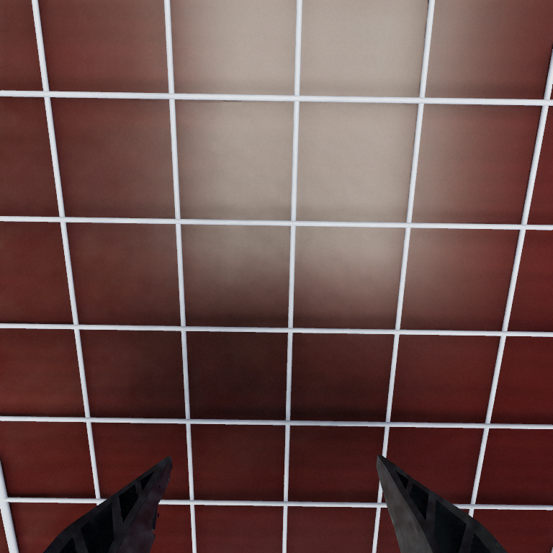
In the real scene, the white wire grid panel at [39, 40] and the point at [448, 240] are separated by 18.4 centimeters, point to point.
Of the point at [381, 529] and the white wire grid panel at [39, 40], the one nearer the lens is the white wire grid panel at [39, 40].
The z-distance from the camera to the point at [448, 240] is 19.8 centimeters.
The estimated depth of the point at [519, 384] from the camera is 21.9 centimeters.
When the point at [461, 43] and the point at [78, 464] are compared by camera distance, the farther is the point at [78, 464].
